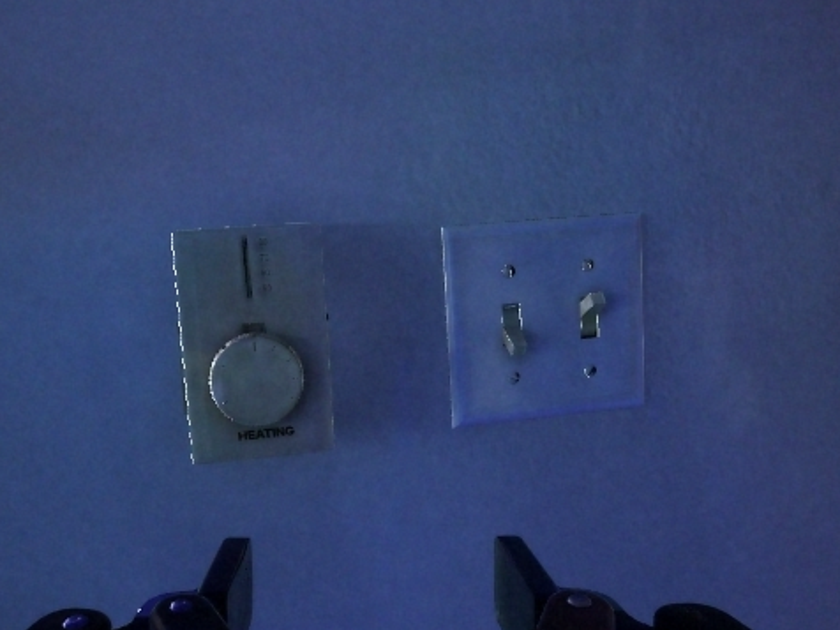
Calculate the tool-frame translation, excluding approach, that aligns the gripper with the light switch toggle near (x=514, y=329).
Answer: The alignment correction needed for the light switch toggle near (x=514, y=329) in the tool frame is 0.086 m to the right and 0.054 m up.
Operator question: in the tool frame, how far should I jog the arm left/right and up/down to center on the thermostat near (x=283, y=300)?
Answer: Move 0.037 m to the left and 0.071 m up.
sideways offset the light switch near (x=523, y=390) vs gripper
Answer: Around 0.092 m to the right.
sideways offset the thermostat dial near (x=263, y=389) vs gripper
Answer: Around 0.046 m to the left.
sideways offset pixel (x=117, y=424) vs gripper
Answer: Around 0.129 m to the left.
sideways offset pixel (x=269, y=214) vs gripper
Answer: Around 0.048 m to the left.
